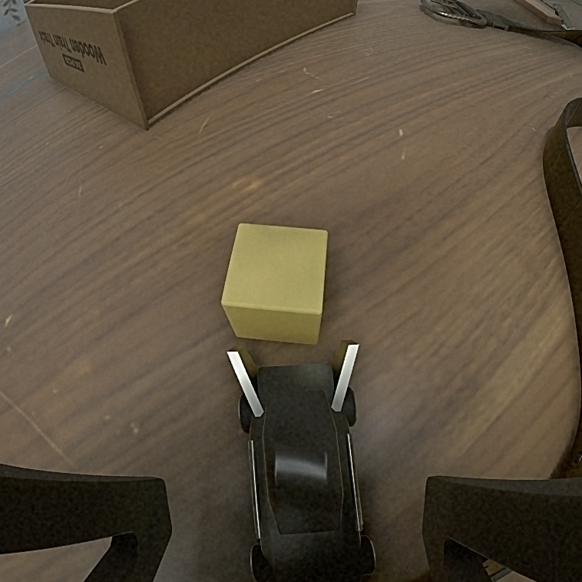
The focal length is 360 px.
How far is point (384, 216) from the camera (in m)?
0.139
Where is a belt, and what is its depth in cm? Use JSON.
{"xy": [574, 239], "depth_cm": 12.9}
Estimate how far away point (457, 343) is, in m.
0.114
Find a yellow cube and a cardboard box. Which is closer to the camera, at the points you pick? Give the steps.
Yellow cube: at (286, 302), depth ≈ 8.8 cm
Cardboard box: at (173, 44), depth ≈ 14.1 cm
Depths: 8.8 < 14.1
Closer: yellow cube
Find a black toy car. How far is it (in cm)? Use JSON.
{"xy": [321, 543], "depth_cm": 6.9}
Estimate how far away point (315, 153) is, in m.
0.155
